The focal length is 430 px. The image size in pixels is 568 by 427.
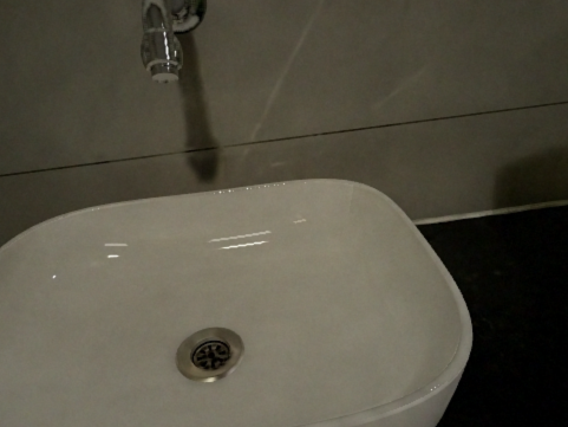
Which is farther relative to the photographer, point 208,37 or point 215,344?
point 208,37

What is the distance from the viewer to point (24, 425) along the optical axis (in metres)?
0.362

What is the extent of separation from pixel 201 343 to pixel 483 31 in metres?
0.497

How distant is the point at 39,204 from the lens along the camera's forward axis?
582 millimetres

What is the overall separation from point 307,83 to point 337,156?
10.9cm

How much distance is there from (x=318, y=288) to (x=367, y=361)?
0.117 meters

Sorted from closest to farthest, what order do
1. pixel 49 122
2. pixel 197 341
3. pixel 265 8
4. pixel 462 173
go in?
pixel 197 341 < pixel 265 8 < pixel 49 122 < pixel 462 173

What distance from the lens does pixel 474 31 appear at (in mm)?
525

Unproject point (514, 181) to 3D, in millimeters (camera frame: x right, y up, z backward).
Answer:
(341, 48, -635)

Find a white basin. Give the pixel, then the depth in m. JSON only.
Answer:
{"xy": [304, 396], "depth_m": 0.371}

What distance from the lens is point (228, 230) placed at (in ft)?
1.785

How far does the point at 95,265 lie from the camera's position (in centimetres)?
52.2

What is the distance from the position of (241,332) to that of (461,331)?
230mm

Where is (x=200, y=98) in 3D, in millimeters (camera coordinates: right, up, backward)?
(-105, 144, -533)

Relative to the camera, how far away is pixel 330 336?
42.8 centimetres

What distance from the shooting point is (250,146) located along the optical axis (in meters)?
0.570

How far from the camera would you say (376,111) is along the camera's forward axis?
22.17 inches

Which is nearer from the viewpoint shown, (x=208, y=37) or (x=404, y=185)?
(x=208, y=37)
